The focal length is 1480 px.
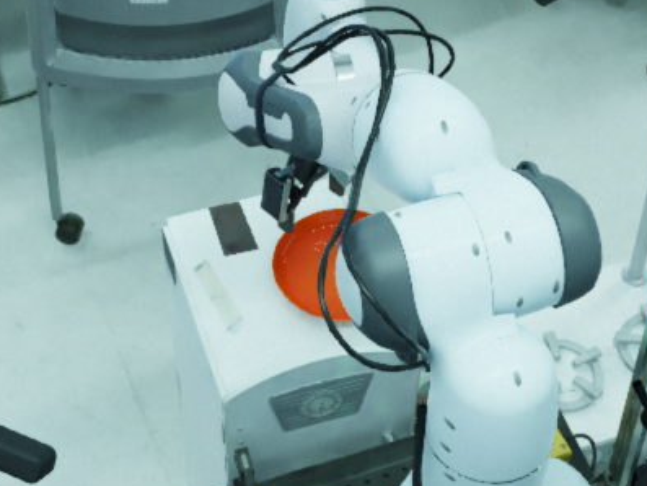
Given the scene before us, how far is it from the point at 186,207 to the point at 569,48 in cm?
98.5

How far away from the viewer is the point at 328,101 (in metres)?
1.33

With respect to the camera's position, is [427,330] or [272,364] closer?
[427,330]

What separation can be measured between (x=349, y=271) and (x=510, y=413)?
0.549ft

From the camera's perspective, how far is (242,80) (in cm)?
147.4

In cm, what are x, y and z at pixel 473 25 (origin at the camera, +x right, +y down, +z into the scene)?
(35.0, -50.8, 344.0)

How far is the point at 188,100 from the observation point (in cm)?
327.2

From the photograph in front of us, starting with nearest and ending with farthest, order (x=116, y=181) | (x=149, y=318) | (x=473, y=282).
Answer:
(x=473, y=282) → (x=149, y=318) → (x=116, y=181)

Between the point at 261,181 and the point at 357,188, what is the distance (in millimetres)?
1933

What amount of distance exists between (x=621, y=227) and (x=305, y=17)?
1663mm

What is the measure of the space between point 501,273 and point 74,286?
1898 mm

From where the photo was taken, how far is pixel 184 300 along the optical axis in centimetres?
193.7

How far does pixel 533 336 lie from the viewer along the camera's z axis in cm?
118.6

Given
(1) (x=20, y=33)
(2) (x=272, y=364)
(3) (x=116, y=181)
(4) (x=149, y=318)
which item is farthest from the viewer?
(1) (x=20, y=33)

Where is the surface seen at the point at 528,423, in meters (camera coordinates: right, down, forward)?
(0.162, 0.142, 1.169)

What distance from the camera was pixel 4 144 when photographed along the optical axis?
10.435ft

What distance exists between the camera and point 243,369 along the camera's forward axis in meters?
1.85

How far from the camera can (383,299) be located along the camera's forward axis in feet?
3.76

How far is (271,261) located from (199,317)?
0.419 ft

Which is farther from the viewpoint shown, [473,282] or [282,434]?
[282,434]

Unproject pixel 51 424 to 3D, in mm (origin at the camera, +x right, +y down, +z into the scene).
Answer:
(-500, 334, 2748)

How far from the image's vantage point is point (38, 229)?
9.961ft
